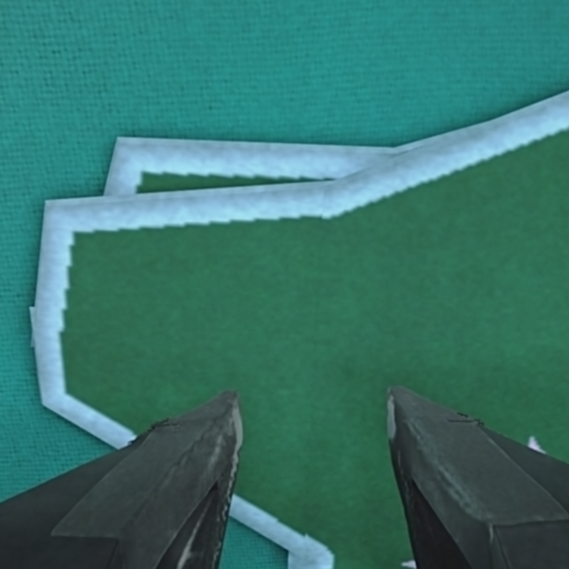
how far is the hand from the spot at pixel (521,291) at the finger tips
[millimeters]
70 mm
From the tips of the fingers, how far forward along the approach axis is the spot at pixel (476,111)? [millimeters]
59 mm
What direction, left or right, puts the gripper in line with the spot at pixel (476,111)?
Right
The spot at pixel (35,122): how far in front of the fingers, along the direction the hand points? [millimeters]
54 mm
